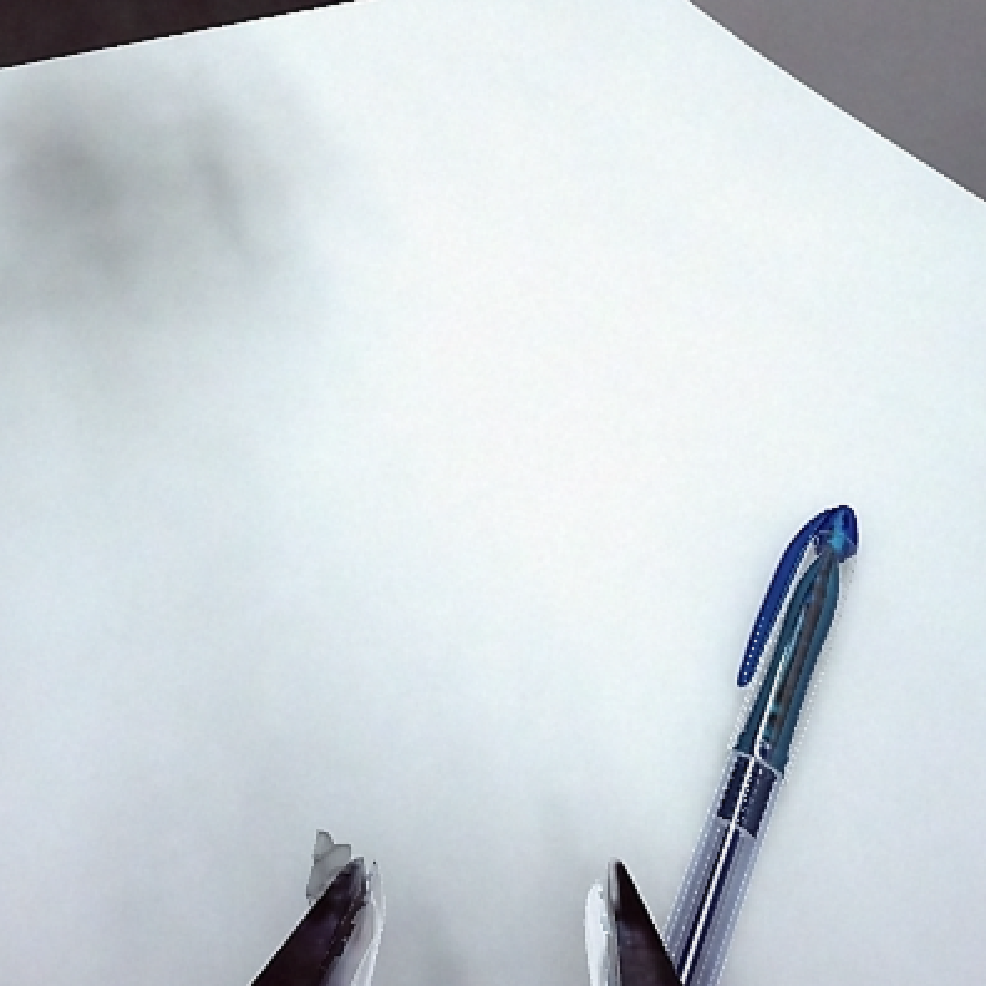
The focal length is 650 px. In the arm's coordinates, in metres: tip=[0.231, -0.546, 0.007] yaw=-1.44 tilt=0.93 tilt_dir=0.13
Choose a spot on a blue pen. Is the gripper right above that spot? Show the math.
Blue pen: pixel (718, 865)
Going straight down, the gripper lands at: (505, 918)
Gap right in the picture ≈ 0.037 m
Gap up in the picture ≈ 0.007 m
Picture right, in the arm's axes = (cos(yaw), sin(yaw)) = (cos(-1.44), sin(-1.44)) = (0.130, -0.991)
Picture up, in the arm's axes = (-sin(yaw), cos(yaw)) = (0.991, 0.130)
Move = gap right · picture right + gap up · picture up = 0.037 · (0.130, -0.991) + 0.007 · (0.991, 0.130) = (0.012, -0.036) m
New position = tip + move = (0.231, -0.546) + (0.012, -0.036) = (0.243, -0.582) m
Distance to move = √(0.012² + (-0.036)²) = 0.038 m
Lined up (within 0.02 m)? 0.038 ≥ 0.02, so no
